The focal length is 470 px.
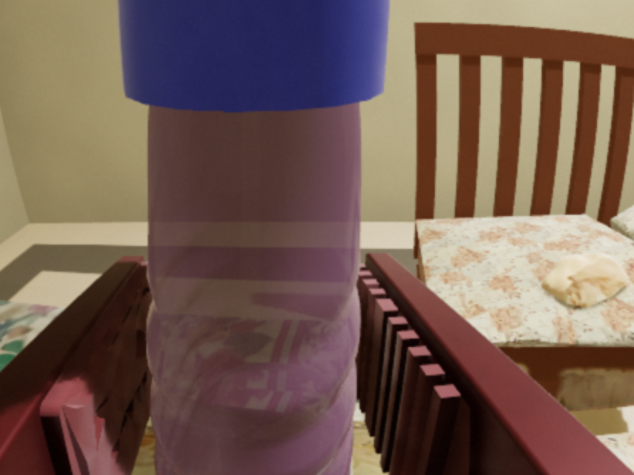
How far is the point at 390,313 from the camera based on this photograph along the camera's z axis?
58 millimetres

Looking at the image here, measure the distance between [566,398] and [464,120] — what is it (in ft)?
2.351

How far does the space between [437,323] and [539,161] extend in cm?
127.6

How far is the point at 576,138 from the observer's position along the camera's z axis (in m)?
1.135

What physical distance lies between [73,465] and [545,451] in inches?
1.53

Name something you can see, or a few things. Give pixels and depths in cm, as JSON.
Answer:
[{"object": "peach cloth", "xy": [575, 282], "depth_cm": 78.4}]

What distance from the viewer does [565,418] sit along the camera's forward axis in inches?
1.29

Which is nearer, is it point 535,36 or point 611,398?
point 611,398

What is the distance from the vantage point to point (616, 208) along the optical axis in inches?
46.35

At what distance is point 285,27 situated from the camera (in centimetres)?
3.6

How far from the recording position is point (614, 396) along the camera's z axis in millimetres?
733

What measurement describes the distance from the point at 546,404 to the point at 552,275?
0.908m

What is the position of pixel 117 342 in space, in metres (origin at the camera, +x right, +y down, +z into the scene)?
(-0.023, 0.012, 0.050)

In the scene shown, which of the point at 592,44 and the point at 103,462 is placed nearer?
the point at 103,462

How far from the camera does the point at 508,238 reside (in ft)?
3.395

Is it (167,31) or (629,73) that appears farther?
(629,73)

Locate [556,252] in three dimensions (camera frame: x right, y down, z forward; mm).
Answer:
(533, 32, 947)

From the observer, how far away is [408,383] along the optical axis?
0.157ft
